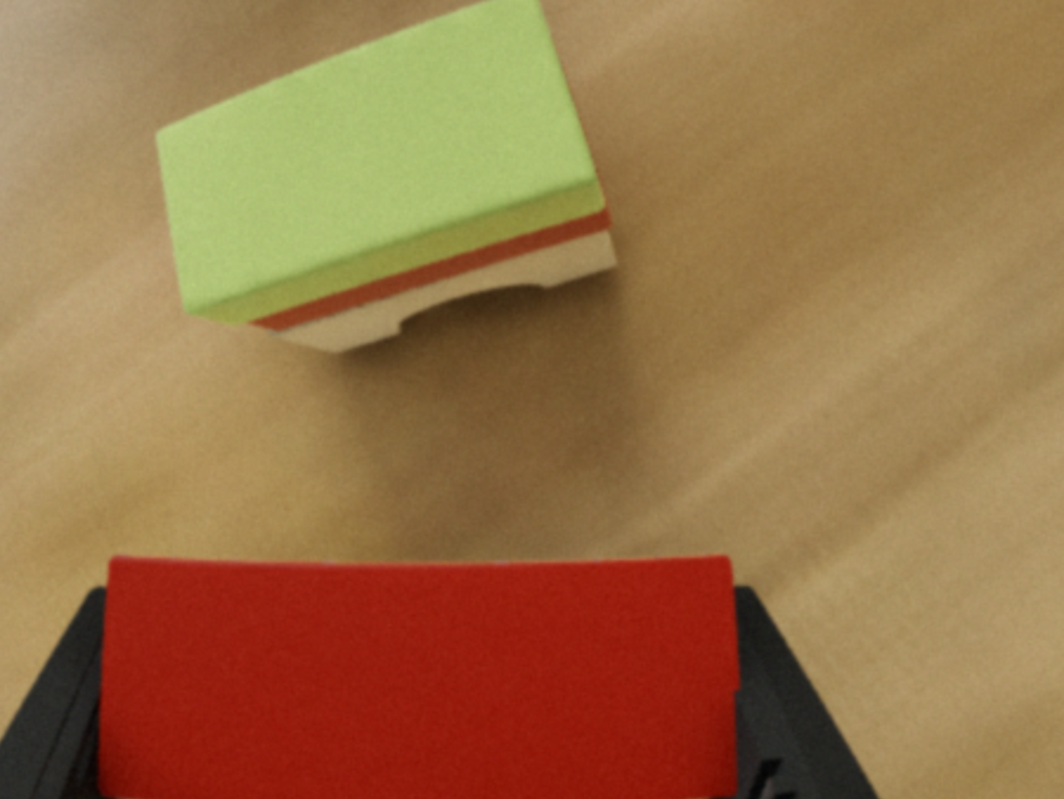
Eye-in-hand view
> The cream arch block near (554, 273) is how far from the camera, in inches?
Looks like 6.0 in.
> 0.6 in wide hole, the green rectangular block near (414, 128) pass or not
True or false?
false
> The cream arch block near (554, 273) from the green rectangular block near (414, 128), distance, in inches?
Roughly 2.0 in in a straight line.
